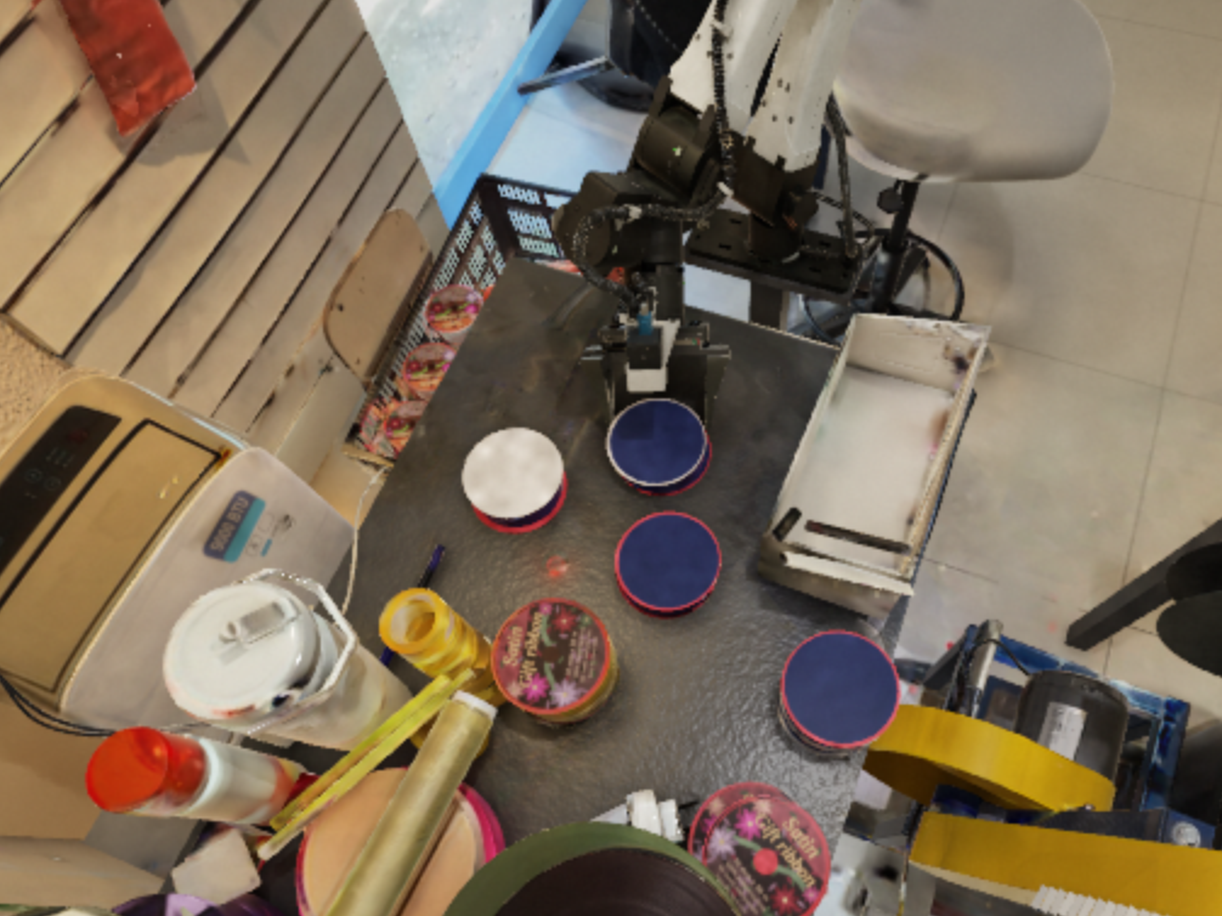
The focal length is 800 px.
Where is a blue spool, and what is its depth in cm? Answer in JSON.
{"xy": [666, 450], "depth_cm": 77.6}
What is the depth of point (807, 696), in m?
0.657
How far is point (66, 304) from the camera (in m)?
1.169
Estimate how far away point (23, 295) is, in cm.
111.3
